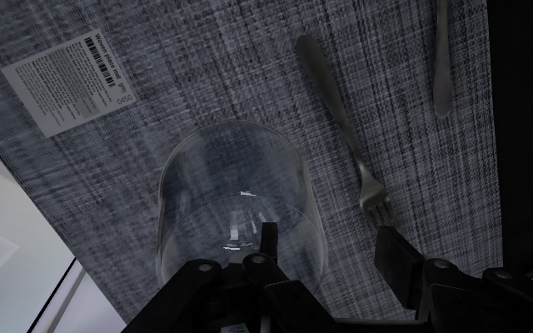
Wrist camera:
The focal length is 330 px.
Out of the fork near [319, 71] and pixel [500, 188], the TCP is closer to the fork near [319, 71].
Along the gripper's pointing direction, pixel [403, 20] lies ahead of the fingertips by 7.2 centimetres.
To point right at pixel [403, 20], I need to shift 5.9 centimetres to the right and 12.0 centimetres up.
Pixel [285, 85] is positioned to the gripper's left.
